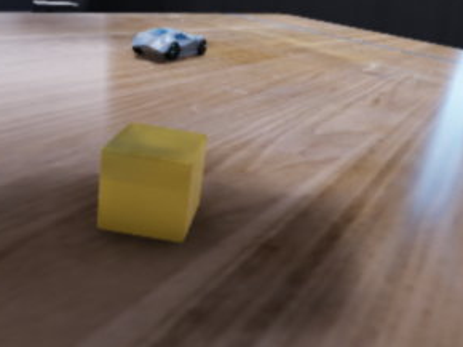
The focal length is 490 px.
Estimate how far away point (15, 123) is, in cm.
20.5
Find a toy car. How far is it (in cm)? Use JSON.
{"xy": [157, 45], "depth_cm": 36.4}
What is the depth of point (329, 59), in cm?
50.6
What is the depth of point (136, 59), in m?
0.36
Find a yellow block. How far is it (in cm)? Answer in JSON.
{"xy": [162, 186], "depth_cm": 13.3}
